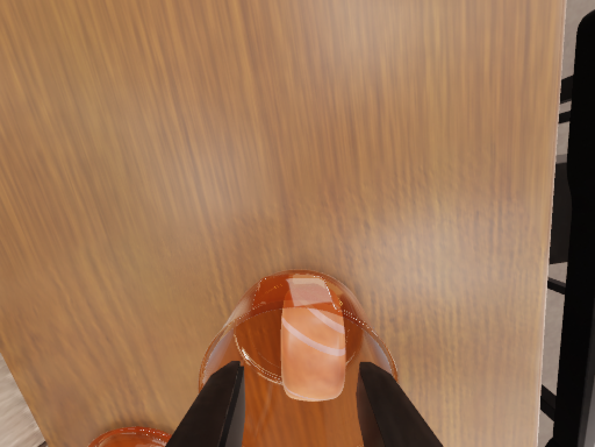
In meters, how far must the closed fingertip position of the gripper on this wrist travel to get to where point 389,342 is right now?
0.07

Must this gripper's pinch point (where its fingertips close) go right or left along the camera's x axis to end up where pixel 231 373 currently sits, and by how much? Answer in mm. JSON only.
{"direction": "left", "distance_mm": 27}

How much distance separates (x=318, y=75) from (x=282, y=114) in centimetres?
2.5

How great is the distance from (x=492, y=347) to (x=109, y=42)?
268 millimetres

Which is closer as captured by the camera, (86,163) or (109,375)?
(86,163)

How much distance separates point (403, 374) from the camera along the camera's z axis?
125mm

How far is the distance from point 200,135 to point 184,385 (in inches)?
6.22

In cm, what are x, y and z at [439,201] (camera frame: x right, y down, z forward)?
(7.7, -1.2, 10.5)

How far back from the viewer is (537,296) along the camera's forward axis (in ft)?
0.37

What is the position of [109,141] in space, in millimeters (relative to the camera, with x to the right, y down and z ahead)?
(-98, -43, 102)

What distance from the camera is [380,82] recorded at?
9.5cm

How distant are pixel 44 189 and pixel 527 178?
0.851 feet

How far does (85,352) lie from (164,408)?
0.06 m

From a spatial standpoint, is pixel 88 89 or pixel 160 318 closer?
pixel 88 89

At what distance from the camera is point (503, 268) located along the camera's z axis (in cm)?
11.1

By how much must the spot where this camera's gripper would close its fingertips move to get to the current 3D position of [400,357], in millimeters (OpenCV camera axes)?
(64, 17, 42)

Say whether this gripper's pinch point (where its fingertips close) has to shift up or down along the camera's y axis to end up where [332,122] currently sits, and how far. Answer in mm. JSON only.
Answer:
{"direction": "up", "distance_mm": 119}

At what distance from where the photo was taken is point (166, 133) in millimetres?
100

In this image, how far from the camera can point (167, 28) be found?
0.09 metres

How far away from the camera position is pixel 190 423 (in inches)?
2.37

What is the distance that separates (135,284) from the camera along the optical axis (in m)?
0.12

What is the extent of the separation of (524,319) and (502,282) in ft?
0.10

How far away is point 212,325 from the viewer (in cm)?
12.1

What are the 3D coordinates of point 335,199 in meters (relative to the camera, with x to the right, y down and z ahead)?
(0.020, -0.013, 0.105)

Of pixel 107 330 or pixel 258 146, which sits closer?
pixel 258 146
